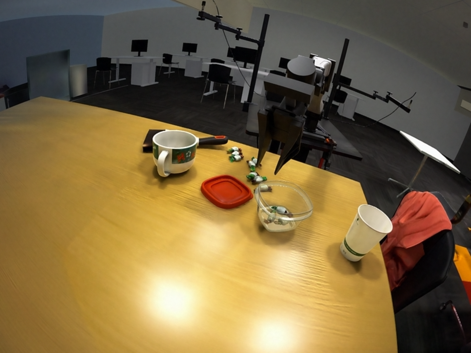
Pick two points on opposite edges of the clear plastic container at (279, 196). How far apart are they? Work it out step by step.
Real size ≈ 11.8 cm
Edges: (257, 209), (310, 200)
Size in pixels = √((310 - 257)² + (209 - 200)²) = 54 px
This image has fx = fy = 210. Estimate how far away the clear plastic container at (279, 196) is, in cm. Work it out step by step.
Distance from the camera = focal length · real size / size in pixels = 210 · 11.8 / 54 = 45.9 cm
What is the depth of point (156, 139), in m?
0.547
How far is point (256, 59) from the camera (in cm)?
120.6
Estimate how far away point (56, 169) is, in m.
0.464
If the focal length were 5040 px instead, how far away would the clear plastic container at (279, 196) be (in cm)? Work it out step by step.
Distance from the camera = focal length · real size / size in pixels = 5040 · 11.8 / 54 = 1101.3 cm
